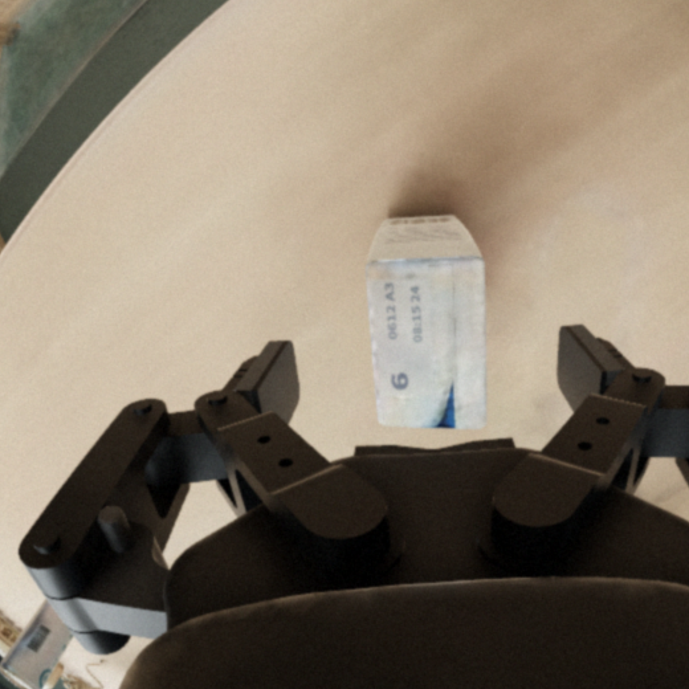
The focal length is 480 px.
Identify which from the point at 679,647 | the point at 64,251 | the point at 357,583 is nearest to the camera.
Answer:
the point at 679,647

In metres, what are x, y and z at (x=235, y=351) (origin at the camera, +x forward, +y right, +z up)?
(0.287, -0.067, -0.006)

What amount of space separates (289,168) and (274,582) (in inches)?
8.59

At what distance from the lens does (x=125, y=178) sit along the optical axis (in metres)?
0.25

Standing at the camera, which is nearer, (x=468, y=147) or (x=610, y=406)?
(x=610, y=406)

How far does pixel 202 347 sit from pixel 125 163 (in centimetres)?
12.1

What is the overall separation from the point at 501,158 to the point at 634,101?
8.5 centimetres

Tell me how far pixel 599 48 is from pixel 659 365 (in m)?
0.20

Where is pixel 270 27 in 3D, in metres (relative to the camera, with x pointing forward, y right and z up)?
(0.210, -0.044, 0.164)

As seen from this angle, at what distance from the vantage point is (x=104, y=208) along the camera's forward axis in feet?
0.86

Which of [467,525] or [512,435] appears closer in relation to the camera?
[467,525]

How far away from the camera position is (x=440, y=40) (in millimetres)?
201

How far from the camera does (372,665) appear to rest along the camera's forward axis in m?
0.03

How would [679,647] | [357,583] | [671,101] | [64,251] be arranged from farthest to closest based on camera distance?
[64,251], [671,101], [357,583], [679,647]

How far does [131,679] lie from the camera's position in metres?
0.03

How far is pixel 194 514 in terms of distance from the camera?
13.83 inches

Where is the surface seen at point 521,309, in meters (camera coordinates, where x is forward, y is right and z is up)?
(0.252, 0.098, 0.018)

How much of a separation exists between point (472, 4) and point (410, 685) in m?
0.26

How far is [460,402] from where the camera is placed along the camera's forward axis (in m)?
0.17

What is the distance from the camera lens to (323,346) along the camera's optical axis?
277mm

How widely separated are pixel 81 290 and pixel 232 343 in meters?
0.12

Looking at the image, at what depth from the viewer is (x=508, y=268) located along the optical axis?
244 mm

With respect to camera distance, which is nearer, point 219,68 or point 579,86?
point 579,86
